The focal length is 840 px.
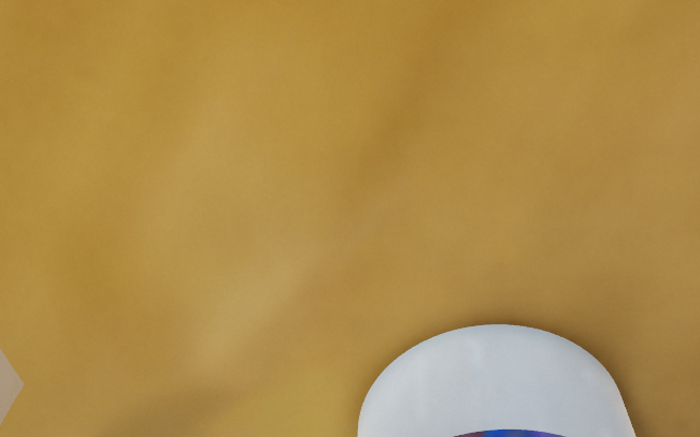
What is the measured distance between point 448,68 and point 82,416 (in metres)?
0.161

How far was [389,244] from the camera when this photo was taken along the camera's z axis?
24.0cm

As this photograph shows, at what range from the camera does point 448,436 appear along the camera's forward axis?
21.6 cm

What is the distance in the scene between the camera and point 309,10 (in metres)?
0.208

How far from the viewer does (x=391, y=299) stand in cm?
24.9

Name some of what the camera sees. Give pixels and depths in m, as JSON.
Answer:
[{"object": "plain white tape roll", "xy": [414, 401], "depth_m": 0.235}]

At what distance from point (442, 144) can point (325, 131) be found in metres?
0.031

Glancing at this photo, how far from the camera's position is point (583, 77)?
0.701 feet

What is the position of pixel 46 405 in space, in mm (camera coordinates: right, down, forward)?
(-95, 59, 273)

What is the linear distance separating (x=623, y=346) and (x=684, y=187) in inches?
2.15

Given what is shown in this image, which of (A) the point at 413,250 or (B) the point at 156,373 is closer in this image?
(A) the point at 413,250

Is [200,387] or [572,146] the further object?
[200,387]

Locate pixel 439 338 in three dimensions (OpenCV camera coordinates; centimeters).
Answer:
(2.7, 3.6, 25.2)

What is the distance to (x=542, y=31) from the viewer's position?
8.20 inches

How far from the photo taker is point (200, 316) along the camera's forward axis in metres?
0.254

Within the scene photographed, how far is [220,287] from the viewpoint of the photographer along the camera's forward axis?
0.249 metres

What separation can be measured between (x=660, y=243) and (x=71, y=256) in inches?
6.61

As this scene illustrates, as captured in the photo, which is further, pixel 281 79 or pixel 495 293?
pixel 495 293
